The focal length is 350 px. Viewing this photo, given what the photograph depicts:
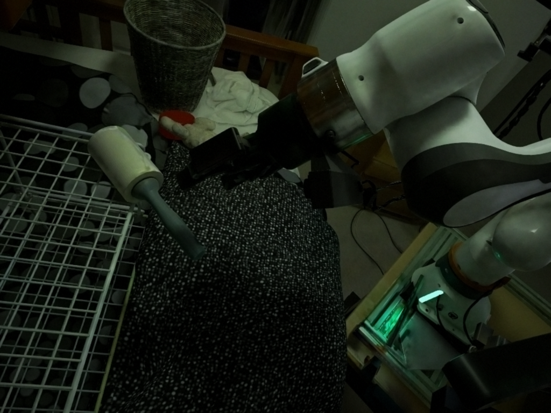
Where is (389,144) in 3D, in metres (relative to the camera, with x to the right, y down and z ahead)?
(0.131, -0.071, 0.402)

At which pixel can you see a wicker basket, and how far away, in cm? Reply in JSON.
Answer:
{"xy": [161, 97], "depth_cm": 107.4}

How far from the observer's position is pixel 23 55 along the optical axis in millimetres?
991

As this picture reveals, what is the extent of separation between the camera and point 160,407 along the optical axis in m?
0.551

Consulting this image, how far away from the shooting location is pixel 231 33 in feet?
4.095

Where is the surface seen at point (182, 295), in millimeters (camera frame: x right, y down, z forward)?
(-171, 164, 644)

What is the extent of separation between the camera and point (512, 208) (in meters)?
0.715

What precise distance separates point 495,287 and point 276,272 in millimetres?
530

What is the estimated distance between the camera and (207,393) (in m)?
0.559

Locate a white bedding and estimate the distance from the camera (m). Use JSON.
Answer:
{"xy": [238, 92], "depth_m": 1.229}

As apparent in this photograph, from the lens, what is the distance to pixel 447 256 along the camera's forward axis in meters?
0.869

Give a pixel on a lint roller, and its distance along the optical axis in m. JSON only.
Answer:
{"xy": [134, 179], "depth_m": 0.472}

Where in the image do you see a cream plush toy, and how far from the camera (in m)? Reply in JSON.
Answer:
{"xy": [203, 129], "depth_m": 1.043}

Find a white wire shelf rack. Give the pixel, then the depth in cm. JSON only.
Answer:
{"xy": [126, 297], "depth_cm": 62.0}

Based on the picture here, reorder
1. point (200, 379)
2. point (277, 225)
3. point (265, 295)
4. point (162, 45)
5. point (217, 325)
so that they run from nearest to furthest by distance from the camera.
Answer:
point (200, 379)
point (217, 325)
point (265, 295)
point (277, 225)
point (162, 45)

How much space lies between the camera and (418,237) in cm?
116.2

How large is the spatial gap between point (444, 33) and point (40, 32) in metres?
1.420

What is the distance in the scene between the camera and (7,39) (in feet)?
3.671

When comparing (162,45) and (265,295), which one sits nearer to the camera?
(265,295)

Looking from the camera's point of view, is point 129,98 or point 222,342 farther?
point 129,98

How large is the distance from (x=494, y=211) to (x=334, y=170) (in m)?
0.158

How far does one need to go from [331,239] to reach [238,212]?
237 millimetres
